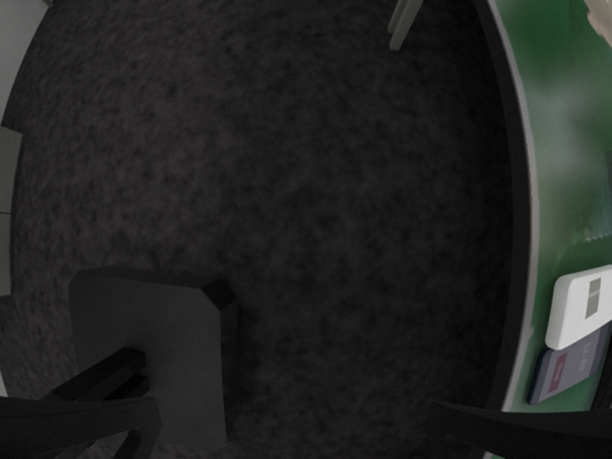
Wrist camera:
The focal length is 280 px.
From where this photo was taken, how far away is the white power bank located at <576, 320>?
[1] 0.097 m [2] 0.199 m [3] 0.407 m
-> [2]
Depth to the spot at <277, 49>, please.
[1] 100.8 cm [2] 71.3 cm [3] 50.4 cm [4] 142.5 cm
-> [1]
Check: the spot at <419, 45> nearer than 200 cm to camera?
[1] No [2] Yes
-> [2]
